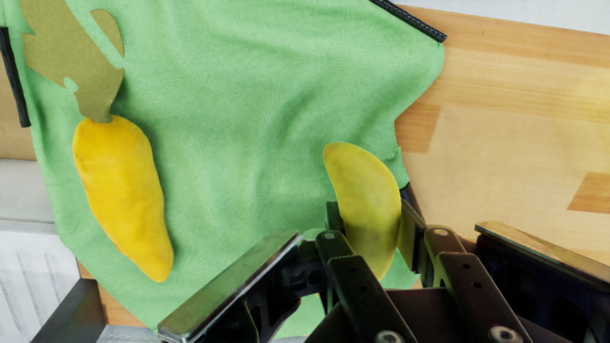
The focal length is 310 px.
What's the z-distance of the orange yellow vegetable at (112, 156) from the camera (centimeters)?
14.5 centimeters.
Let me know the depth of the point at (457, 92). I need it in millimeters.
176 millimeters.
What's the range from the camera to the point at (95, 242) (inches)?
8.2 inches.
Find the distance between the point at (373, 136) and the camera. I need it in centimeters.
17.7 centimeters.
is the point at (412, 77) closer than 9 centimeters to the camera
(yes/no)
No.
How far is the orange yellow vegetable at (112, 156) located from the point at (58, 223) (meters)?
0.092 meters.
